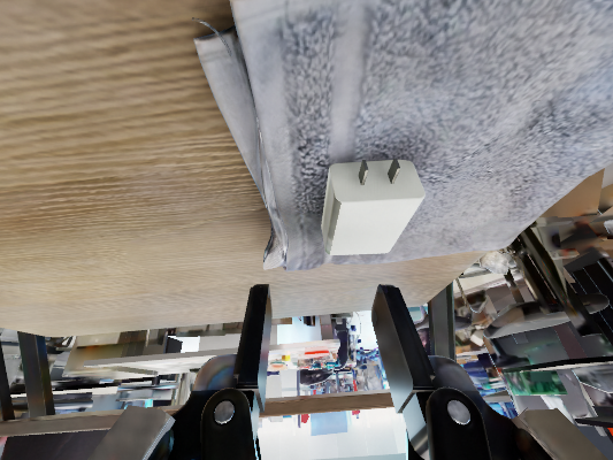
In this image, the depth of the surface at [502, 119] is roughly 10.1 centimetres.
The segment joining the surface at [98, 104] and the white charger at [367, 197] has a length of 11.8 centimetres.
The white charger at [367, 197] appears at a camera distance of 10.6 centimetres.
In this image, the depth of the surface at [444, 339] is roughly 40.8 centimetres.
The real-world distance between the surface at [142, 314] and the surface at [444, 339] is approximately 45.0 centimetres.
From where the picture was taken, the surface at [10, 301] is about 27.4 centimetres away.
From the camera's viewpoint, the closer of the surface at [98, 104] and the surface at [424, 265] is the surface at [98, 104].
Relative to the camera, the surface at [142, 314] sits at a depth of 35.1 centimetres.
